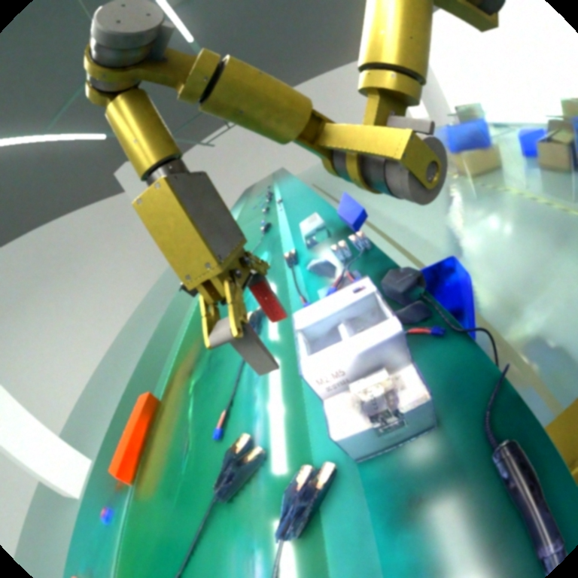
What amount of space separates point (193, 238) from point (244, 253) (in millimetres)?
92

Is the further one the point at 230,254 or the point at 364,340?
the point at 364,340

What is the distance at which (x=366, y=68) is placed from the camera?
226 millimetres

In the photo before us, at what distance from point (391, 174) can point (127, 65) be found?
268mm

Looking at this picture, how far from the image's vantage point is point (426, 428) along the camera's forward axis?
291 millimetres

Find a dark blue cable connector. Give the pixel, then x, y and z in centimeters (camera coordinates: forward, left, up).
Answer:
[302,484], at (30.6, -2.0, -27.7)

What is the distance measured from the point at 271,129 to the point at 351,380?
29.7 cm

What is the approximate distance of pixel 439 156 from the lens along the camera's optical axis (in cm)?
21.9

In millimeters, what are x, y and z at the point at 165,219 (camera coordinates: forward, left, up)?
(194, 99, 56)

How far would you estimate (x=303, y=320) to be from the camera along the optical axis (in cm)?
36.9

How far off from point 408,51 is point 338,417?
417 millimetres

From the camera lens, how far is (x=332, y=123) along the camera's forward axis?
27.6 cm

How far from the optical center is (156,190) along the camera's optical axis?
0.603ft

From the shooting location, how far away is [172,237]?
201 mm

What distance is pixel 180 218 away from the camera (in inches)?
7.61

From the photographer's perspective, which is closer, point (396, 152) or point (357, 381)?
point (396, 152)

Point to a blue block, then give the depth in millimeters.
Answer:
[353, 219], 928 millimeters

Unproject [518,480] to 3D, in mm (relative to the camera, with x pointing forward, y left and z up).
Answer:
(152, -243, -203)
